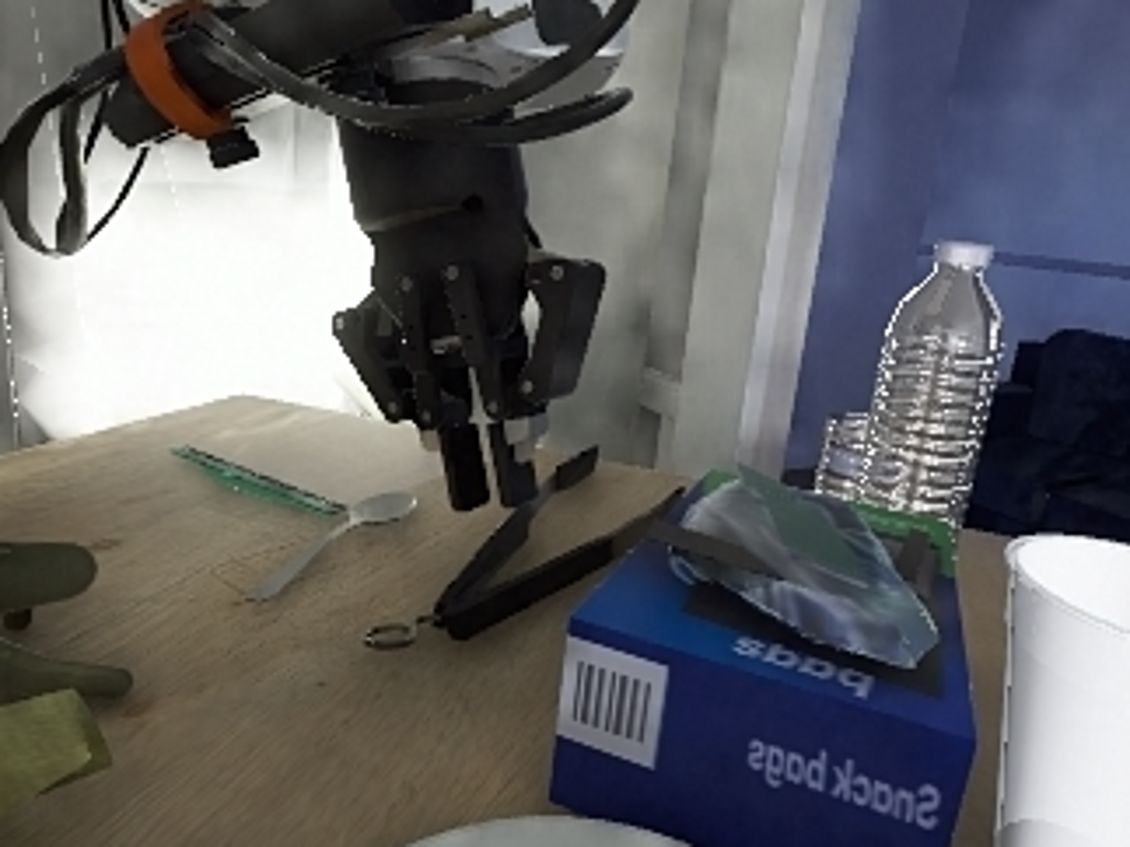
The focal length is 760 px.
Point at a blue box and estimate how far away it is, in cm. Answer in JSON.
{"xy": [694, 687], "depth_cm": 24.1}
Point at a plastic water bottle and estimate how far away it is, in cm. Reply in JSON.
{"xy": [960, 383], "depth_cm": 40.7}
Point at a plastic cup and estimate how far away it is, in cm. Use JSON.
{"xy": [1100, 687], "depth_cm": 21.8}
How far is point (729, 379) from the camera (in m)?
0.880
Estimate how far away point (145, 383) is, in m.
1.172
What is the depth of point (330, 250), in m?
1.260
